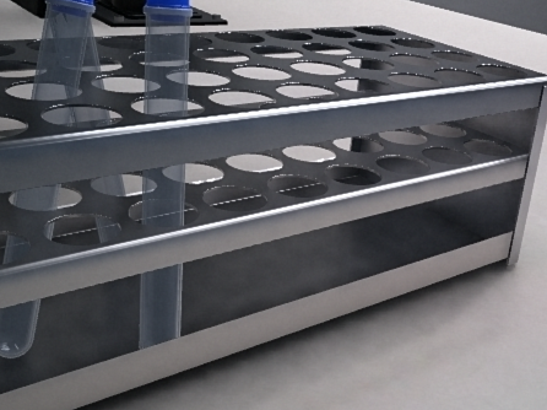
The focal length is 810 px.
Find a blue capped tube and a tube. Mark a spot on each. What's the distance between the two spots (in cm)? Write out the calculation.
Blue capped tube: pixel (173, 102), depth ≈ 23.5 cm
Tube: pixel (60, 68), depth ≈ 23.5 cm
Offset across the image ≈ 3.4 cm
Depth offset = 23.5 − 23.5 = 0.0 cm
Total distance = √(offset across the image² + depth offset²) = √(3.4² + 0.0²) = 3.4 cm
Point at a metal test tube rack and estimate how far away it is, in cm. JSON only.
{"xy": [334, 249], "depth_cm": 34.9}
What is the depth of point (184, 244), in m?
0.238
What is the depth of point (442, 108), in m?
0.296
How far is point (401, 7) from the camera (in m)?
1.074
